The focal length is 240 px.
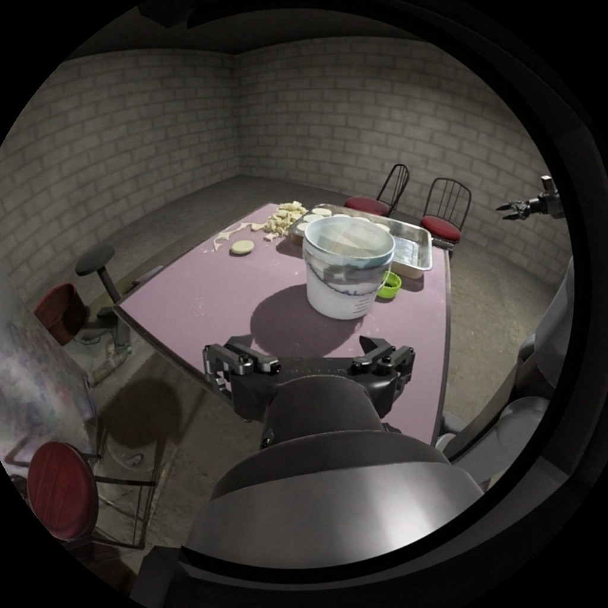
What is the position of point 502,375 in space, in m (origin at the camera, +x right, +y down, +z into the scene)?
(1.450, 0.522, 1.234)

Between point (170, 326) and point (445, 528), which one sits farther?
point (170, 326)

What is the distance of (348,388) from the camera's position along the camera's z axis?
0.278 ft

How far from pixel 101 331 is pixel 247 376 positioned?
6.230ft

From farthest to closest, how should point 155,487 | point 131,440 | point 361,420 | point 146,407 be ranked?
1. point 146,407
2. point 131,440
3. point 155,487
4. point 361,420

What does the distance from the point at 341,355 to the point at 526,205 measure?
0.781 meters

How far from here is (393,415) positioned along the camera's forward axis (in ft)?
1.225

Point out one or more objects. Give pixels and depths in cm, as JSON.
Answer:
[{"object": "white bucket", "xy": [350, 281], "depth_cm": 45.5}, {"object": "red chair", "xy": [148, 484], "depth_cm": 67.7}]

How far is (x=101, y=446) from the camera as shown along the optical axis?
0.767m

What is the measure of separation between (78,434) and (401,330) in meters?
1.496

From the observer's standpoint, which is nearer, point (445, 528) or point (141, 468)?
point (445, 528)

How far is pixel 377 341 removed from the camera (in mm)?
185

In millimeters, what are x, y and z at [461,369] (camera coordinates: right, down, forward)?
(1049, 437, 1284)

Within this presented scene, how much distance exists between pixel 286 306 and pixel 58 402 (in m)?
1.211

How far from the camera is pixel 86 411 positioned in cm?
79.6

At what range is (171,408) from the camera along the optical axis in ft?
3.354

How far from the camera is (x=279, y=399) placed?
8.6cm

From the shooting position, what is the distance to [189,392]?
3.612 ft
